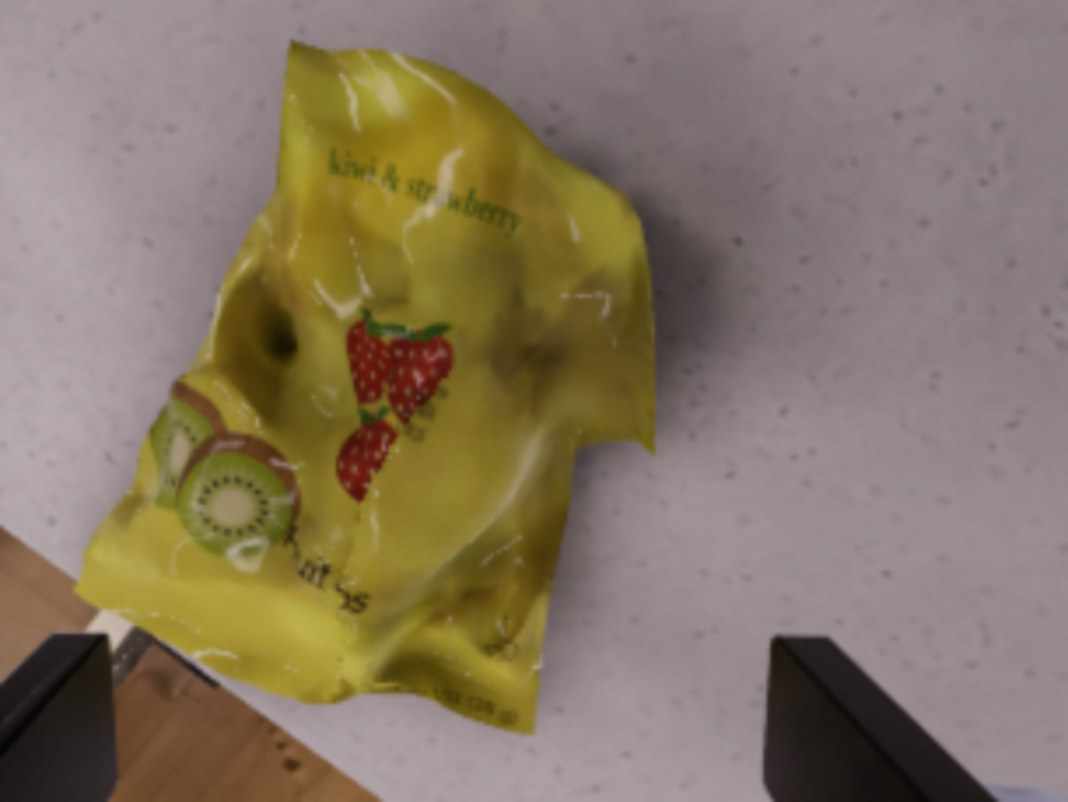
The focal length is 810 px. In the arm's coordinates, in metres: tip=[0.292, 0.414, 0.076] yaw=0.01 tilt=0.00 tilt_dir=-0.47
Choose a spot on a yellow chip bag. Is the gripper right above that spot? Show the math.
Yellow chip bag: pixel (460, 267)
Going straight down, the gripper lands at: (435, 533)
Offset right in the image ≈ 0.005 m
Offset up in the image ≈ 0.055 m
Image right, in the arm's axes = (cos(yaw), sin(yaw)) = (cos(0.01), sin(0.01)) = (1.000, 0.010)
Image up, in the arm's axes = (-sin(yaw), cos(yaw)) = (-0.010, 1.000)
Move = offset right * image right + offset up * image up = 0.005 * (1.000, 0.010) + 0.055 * (-0.010, 1.000) = (0.004, 0.055) m
Goal = tip + move = (0.292, 0.414) + (0.004, 0.055) = (0.296, 0.469) m
Length of the move = sqrt(0.004^2 + 0.055^2) = 0.055 m
Lined up (within 0.02 m)? 0.055 >= 0.02, so no
